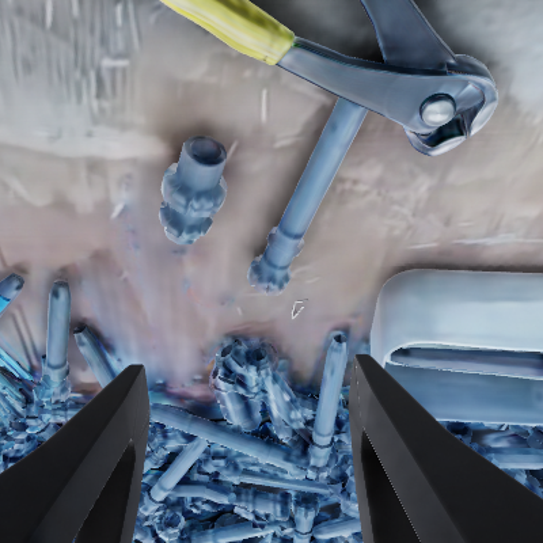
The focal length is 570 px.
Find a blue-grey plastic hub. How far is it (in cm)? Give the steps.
Location: (200, 192)
Edge pixels: (161, 188), (226, 192)
Span in pixels = √((226 - 161)² + (192 - 188)²) = 65 px
Real span ≈ 2.3 cm
Distance from the camera = focal length · real span / span in pixels = 570 · 2.3 / 65 = 20.2 cm
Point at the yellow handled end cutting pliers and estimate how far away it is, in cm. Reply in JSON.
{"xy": [436, 88], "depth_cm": 16.5}
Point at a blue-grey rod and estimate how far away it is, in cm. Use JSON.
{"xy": [285, 234], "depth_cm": 21.7}
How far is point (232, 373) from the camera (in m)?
0.292
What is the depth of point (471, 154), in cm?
19.8
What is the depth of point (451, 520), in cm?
6.1
